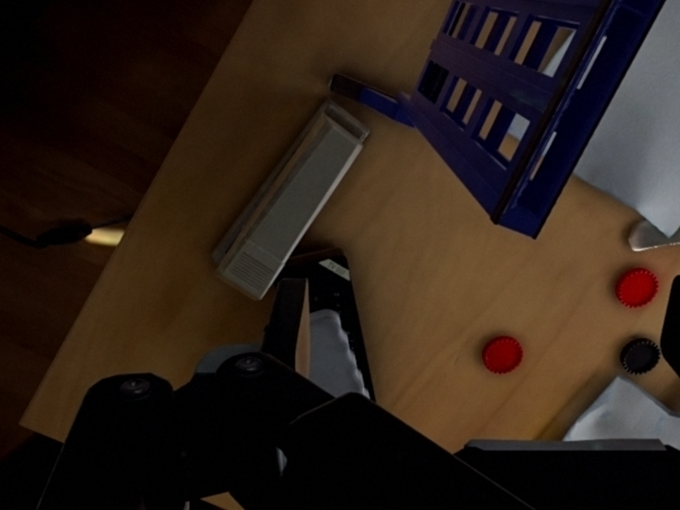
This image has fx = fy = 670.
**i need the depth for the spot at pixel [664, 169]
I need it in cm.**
47.4

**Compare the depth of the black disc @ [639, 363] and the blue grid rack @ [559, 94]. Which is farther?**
black disc

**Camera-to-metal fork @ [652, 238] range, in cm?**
50.9

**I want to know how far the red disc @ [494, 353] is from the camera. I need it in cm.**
53.5

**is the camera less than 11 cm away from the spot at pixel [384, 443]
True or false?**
true

